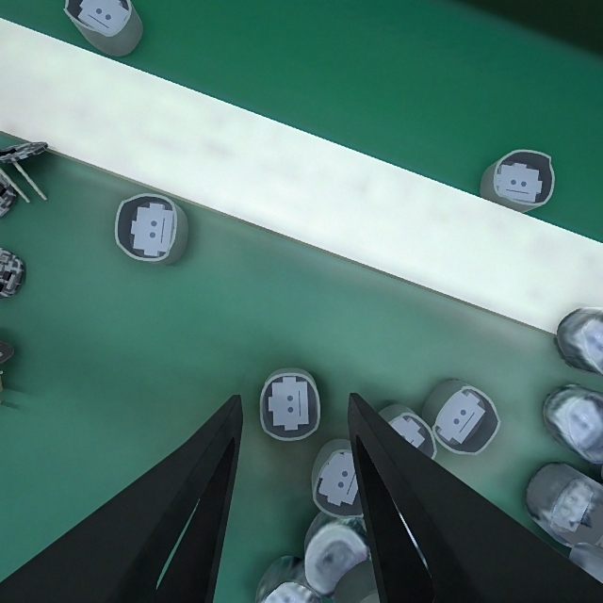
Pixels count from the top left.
How much larger is the depth of point (480, 420) than that of point (377, 541) (inches)? Return JSON.
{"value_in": 1.7}
The grey housing near (148, 226) is how far from the camera (inches)? Return JSON.
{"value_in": 4.5}
Depth reading at point (477, 435) (inches)? Return JSON.
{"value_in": 4.6}
checking depth order, point (187, 229) or point (213, 498) nearer the camera? Return JSON.
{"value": "point (213, 498)"}
